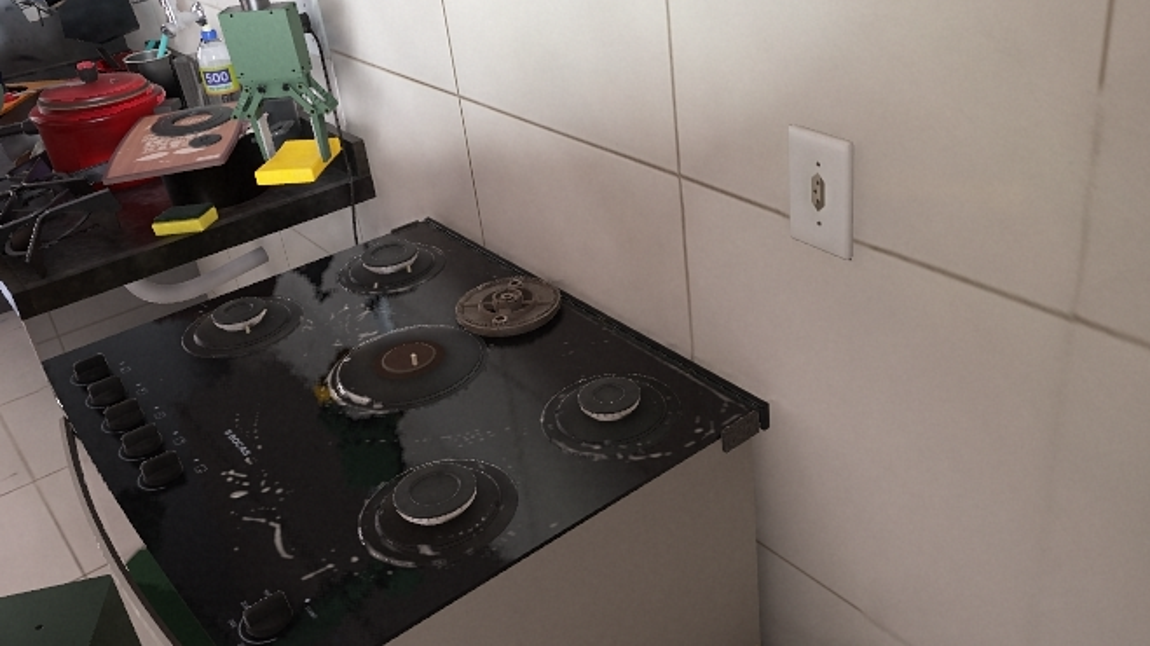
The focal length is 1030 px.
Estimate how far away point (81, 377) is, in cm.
131.1
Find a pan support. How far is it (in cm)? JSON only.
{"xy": [61, 205], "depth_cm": 160.0}
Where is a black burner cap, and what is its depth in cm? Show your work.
Location: (437, 482)
Edges: (394, 504), (474, 477)
Span in the image = √((474 - 394)² + (504 - 477)²) = 84 px
Physical span ≈ 8.1 cm
Distance = focal length · physical span / span in the image = 1030 · 8.1 / 84 = 99.3 cm
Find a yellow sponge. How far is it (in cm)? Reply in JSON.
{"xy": [294, 159], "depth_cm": 144.2}
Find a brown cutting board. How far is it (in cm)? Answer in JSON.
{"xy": [138, 154], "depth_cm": 167.6}
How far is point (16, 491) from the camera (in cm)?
259.1
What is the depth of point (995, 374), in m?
0.91
